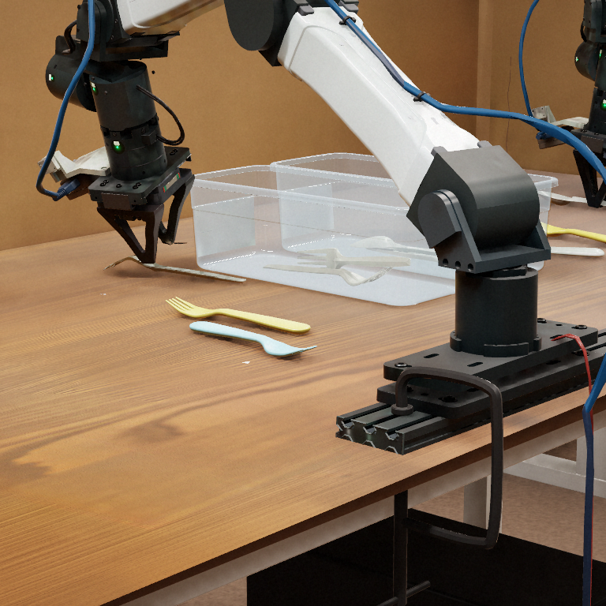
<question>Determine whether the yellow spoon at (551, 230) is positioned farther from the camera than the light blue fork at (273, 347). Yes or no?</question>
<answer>Yes</answer>
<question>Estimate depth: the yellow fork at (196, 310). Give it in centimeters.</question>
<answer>About 153 cm</answer>
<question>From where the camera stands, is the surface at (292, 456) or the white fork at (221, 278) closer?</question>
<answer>The surface at (292, 456)</answer>
